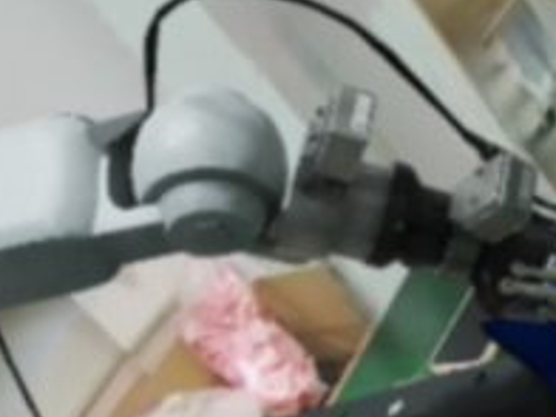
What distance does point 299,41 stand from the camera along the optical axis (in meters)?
1.61

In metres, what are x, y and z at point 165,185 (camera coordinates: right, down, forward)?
(-0.065, -0.013, 0.837)

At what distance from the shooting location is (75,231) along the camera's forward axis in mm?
855

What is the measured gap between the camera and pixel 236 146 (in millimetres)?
833

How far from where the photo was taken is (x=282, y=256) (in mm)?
906

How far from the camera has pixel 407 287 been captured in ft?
5.35

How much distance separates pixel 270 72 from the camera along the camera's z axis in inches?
61.95

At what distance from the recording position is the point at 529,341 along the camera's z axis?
91.4cm

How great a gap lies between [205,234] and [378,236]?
103 mm

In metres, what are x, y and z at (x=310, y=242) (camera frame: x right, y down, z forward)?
(0.020, 0.021, 0.849)

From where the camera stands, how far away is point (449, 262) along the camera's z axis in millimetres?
851

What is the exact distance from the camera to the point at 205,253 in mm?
867

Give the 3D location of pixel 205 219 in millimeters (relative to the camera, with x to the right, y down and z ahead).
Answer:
(-42, 7, 834)
